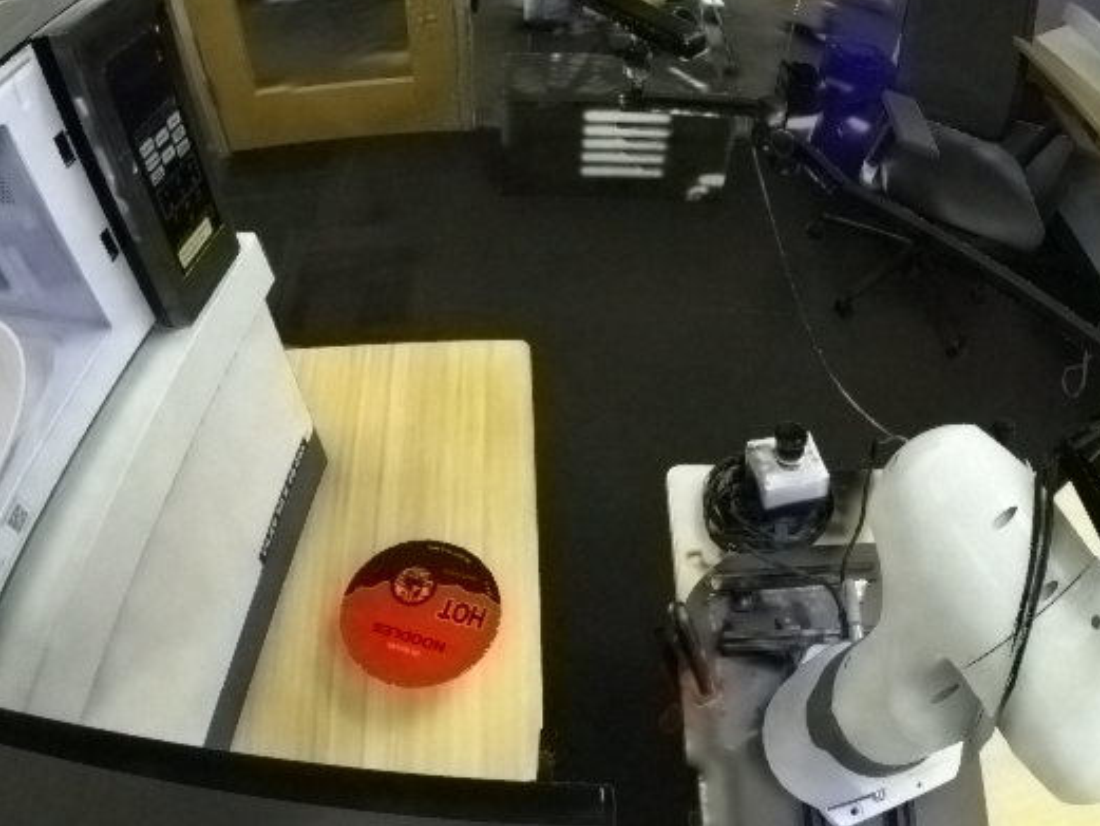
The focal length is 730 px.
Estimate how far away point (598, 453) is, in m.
1.75
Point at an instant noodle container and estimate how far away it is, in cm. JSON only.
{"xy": [395, 632], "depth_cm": 62.4}
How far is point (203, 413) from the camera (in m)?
0.51
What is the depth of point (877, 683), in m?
0.45
